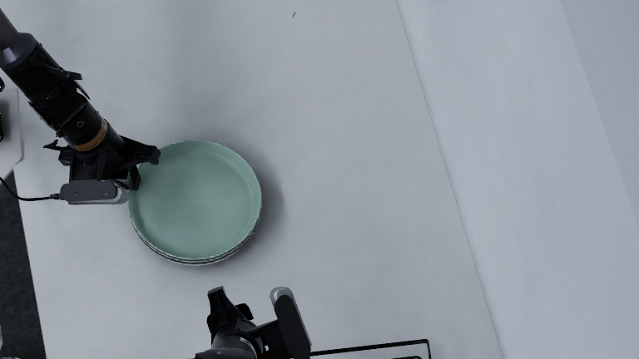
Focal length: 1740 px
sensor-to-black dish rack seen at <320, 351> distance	2.22 m
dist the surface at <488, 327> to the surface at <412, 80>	0.40 m
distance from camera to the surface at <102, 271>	2.39 m
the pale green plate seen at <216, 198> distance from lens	2.43 m
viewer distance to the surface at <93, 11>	2.58 m
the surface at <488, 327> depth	2.38 m
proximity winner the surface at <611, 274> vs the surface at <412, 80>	the surface at <611, 274>
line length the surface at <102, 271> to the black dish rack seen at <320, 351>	0.36 m
